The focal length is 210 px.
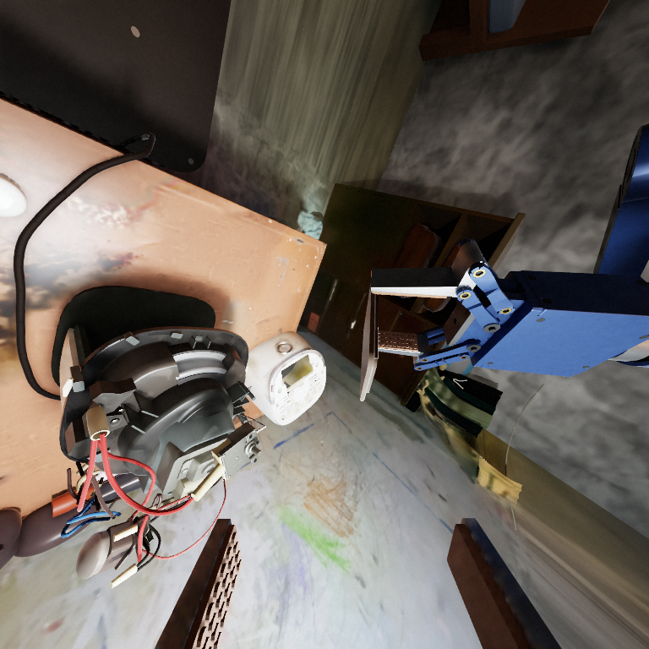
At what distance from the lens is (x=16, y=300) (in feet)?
0.798

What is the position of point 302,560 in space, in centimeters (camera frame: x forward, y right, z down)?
(47.8, -5.0, 53.0)

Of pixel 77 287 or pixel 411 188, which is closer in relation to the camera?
pixel 77 287

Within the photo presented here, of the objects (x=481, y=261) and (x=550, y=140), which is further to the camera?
(x=550, y=140)

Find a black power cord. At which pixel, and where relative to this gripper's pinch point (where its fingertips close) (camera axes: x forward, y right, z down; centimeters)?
(92, 170), offset (14.8, -26.6, -24.7)

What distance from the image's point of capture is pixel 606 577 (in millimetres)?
729

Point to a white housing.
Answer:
(267, 359)

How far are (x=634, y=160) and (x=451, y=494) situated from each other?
997mm

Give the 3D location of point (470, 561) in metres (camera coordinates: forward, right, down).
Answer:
(0.067, 0.046, 0.074)

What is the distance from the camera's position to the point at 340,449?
0.785 meters

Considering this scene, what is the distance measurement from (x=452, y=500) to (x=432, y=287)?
993mm

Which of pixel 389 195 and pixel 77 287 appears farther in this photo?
pixel 389 195

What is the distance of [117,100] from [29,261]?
15.76 inches

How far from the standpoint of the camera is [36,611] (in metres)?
0.318

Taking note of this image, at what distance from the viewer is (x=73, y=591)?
343mm

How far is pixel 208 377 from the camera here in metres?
0.267

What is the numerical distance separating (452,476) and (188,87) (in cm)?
147.1

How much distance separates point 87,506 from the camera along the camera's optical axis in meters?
0.199

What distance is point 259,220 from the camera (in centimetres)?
41.1
